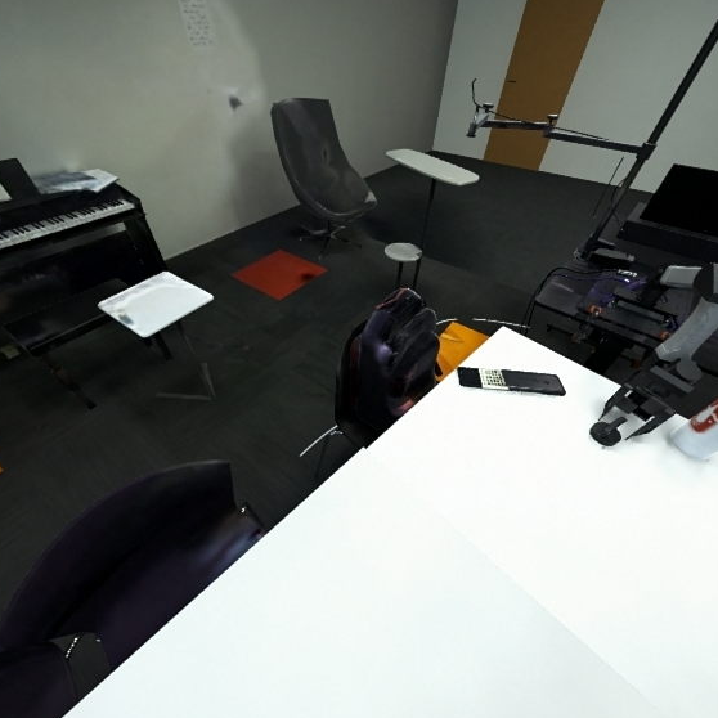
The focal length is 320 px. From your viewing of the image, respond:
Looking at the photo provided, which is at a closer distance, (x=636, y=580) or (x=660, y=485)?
(x=636, y=580)

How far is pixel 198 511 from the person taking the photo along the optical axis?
0.847 m

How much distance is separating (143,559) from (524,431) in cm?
107.0

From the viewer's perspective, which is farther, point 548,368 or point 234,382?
point 234,382

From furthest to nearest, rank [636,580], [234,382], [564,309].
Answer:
[234,382]
[564,309]
[636,580]

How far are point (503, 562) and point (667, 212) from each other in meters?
1.768

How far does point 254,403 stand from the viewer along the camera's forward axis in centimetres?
182.6

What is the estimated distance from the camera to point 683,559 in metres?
0.691

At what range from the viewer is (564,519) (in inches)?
29.03

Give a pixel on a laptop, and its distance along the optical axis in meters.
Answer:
(710, 206), 1.432 meters

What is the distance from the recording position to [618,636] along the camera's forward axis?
587 mm

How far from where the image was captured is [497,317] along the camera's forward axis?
252.7 cm

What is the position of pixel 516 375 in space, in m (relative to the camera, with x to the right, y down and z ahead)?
(0.497, 0.058, 1.037)

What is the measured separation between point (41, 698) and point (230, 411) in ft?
3.985

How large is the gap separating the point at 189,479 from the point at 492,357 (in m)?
0.987

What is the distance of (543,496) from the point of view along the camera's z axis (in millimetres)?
775

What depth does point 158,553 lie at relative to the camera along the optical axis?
82.2 cm

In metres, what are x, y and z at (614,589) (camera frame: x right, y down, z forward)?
(0.515, 0.472, 0.641)
